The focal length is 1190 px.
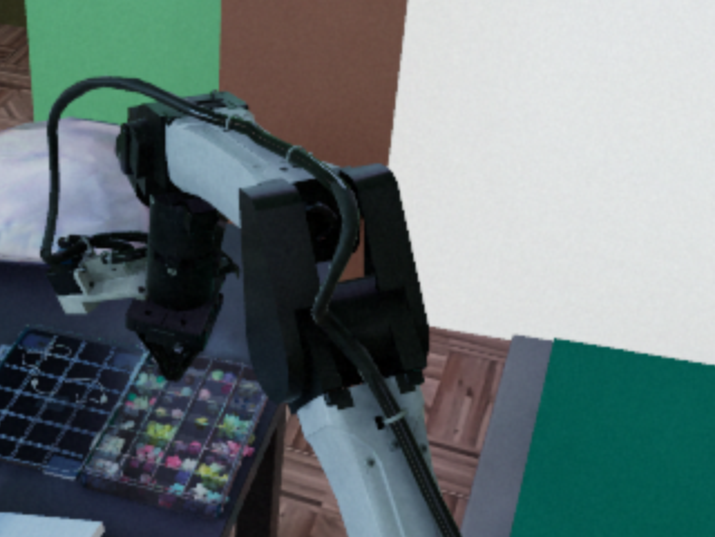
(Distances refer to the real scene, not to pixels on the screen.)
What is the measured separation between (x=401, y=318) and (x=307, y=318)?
0.06m

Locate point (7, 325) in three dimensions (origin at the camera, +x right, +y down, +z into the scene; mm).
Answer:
(-344, 56, 1142)

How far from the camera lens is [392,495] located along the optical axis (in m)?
0.66

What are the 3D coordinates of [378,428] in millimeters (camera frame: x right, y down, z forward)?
(11, 90, 677)

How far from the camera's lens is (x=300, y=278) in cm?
67.0

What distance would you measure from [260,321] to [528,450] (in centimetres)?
106.9

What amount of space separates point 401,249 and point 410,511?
0.15 metres

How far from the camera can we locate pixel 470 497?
1610 mm

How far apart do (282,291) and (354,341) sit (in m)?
0.05

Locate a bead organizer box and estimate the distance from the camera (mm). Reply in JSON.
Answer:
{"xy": [1, 421], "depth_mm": 1028}

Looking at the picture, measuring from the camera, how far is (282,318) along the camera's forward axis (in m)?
0.66

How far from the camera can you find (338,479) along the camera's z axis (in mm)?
683

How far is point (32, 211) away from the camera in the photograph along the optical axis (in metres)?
1.18

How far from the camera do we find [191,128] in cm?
81.4

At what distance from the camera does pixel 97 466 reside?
98.8 centimetres
